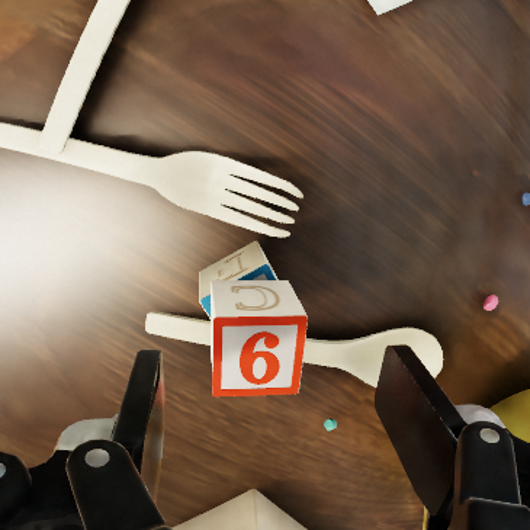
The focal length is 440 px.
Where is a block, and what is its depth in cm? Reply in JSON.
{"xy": [244, 317], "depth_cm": 12.9}
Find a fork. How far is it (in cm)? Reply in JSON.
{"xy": [205, 183], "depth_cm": 17.3}
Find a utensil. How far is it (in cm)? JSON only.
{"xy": [87, 55], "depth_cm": 14.4}
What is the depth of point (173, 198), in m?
0.171
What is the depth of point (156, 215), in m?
0.180
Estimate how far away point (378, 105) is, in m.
0.162
